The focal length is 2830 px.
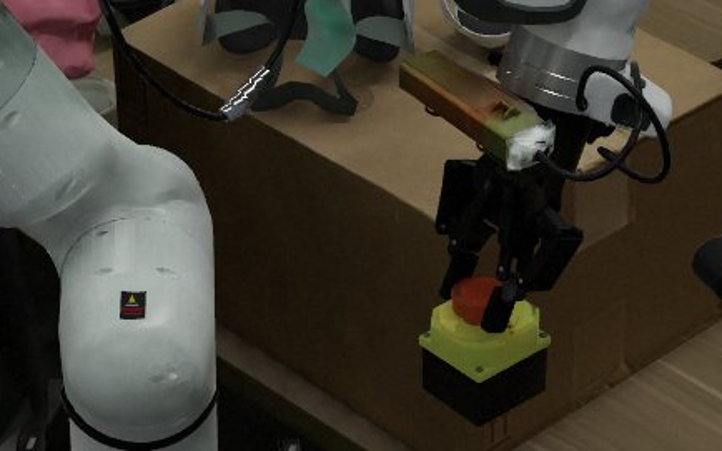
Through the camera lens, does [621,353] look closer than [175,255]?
No

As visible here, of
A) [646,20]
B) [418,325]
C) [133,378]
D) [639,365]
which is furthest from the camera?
[646,20]

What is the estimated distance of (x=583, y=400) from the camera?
2557 millimetres

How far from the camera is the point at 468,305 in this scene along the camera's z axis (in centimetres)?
211.2

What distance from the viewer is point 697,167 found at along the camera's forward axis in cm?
253.2

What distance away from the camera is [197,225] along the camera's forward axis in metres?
2.01

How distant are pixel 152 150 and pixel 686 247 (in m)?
0.69

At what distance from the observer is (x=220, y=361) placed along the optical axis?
2627mm

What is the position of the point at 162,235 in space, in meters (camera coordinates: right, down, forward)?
(-0.138, 0.007, 1.965)

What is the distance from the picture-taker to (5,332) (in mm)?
2868

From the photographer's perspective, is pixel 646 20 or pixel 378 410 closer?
pixel 378 410

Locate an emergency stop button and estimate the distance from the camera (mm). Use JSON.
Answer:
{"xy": [466, 386], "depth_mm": 2135}

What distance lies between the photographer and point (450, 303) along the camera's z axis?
7.085 ft

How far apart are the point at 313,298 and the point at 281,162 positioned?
13.3cm

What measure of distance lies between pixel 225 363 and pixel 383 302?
229mm

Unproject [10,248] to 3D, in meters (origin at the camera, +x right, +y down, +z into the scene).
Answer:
(-0.347, 0.023, 2.804)

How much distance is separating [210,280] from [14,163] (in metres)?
0.18

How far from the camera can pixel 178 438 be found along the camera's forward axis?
2013 mm
